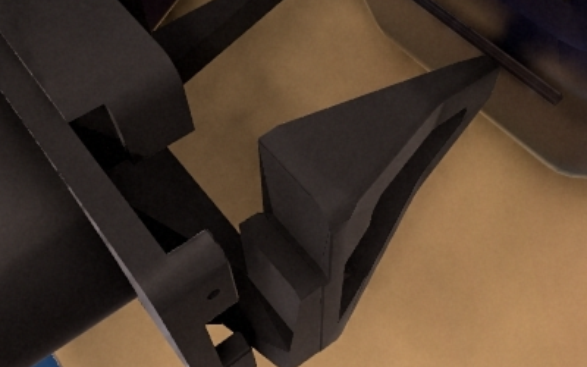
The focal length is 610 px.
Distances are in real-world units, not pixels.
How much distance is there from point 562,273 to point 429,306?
45 millimetres

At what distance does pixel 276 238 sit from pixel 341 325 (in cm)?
3.8

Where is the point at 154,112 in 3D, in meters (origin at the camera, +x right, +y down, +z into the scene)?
(-0.026, -0.013, 0.116)

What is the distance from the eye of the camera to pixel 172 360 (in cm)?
25.2

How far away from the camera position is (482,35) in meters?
0.144

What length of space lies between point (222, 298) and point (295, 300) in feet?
0.056

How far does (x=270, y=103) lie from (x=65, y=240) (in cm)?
15.6

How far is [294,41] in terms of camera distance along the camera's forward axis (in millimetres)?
260

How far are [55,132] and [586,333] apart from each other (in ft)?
0.530

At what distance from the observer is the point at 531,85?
0.136 meters

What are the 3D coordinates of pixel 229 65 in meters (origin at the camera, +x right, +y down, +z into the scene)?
(-0.028, -0.052, 0.273)

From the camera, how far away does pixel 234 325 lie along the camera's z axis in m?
0.146

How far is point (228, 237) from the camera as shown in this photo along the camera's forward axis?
0.147m

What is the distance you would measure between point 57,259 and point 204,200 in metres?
0.046

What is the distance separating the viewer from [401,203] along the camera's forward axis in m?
0.148

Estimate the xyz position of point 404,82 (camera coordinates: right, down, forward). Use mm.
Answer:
(23, -21, 126)

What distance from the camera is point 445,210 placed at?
0.212 meters

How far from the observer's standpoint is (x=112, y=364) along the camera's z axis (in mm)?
267
